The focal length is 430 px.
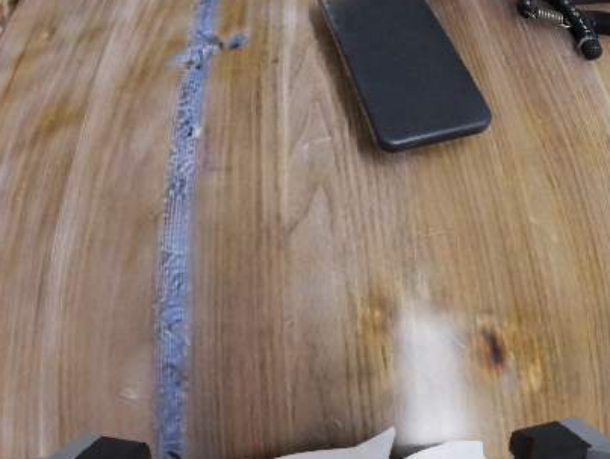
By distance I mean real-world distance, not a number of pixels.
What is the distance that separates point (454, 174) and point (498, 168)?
3.5 centimetres

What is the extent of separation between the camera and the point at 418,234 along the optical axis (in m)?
0.28

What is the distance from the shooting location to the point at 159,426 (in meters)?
0.24

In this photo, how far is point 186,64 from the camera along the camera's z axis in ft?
1.11

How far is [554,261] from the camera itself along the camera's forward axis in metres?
0.26

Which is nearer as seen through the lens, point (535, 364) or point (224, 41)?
point (535, 364)

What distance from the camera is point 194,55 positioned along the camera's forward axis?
13.45 inches

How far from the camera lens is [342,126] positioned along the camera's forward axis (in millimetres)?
308

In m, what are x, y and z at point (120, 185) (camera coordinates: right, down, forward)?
(-0.137, -0.031, 0.301)

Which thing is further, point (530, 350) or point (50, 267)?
point (50, 267)

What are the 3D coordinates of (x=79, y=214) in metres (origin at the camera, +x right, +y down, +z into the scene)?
(-0.168, -0.009, 0.294)

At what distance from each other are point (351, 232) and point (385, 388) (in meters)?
0.10

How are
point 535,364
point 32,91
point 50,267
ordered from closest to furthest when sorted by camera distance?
point 535,364, point 50,267, point 32,91

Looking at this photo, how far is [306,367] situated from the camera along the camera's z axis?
9.88 inches

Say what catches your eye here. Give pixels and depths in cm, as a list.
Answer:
- black hand grip exerciser (586, 28): 31.6 cm
- black phone (391, 49): 28.6 cm

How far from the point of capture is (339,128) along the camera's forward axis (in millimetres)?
308

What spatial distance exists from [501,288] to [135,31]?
379 mm

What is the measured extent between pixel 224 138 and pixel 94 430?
0.22 meters
